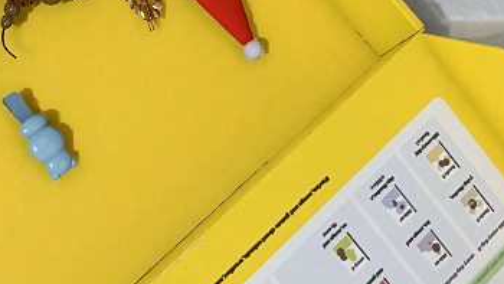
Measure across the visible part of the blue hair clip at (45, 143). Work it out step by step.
Actual size ≈ 5.5 cm
Endpoints: (7, 96), (68, 171)
Size in pixels = √((68 - 7)² + (171 - 96)²) = 97 px
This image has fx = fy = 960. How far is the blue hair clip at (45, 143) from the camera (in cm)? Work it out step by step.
Depth = focal length · actual size / size in pixels = 960 · 5.5 / 97 = 54.4 cm
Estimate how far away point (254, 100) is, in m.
0.60
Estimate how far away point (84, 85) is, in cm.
57.2
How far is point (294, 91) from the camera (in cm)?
60.4
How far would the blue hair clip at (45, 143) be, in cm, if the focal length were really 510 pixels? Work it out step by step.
Depth = focal length · actual size / size in pixels = 510 · 5.5 / 97 = 28.9 cm
